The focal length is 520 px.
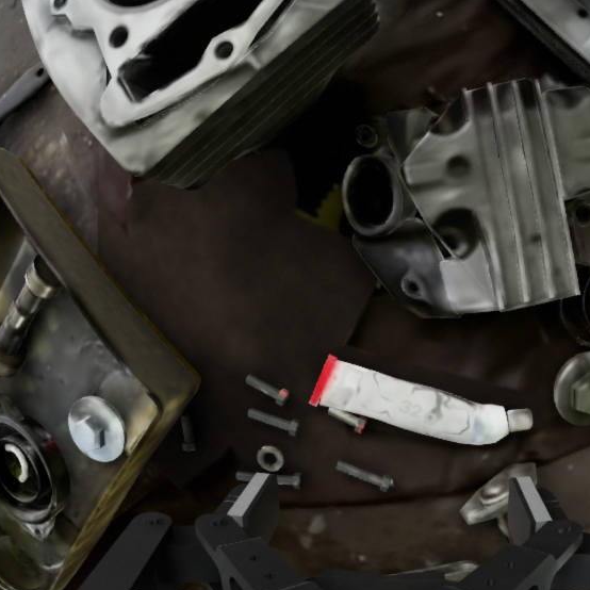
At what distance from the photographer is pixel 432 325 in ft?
0.843

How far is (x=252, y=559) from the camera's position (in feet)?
0.405

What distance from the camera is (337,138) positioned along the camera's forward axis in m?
0.261

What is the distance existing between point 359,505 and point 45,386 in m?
0.202

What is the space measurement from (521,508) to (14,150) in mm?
352

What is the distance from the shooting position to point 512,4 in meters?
0.215

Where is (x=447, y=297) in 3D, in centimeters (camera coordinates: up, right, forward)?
(-0.2, 6.7, 22.3)

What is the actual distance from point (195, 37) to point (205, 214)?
0.344 feet

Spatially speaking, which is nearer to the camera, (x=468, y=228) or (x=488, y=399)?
(x=468, y=228)

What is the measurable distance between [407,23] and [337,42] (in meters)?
0.082

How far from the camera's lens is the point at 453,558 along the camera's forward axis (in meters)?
0.268

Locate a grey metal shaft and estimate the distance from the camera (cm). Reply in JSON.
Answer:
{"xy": [4, 341], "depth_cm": 29.3}

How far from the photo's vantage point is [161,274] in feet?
0.956

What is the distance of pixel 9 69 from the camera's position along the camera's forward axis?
12.49 inches

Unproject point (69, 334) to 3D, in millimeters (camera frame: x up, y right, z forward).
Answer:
(-29, -138, 303)

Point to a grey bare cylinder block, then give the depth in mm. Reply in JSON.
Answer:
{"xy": [225, 42], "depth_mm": 171}

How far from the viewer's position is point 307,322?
272mm

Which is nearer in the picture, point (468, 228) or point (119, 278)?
point (468, 228)

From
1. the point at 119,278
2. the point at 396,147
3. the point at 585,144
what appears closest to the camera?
the point at 585,144
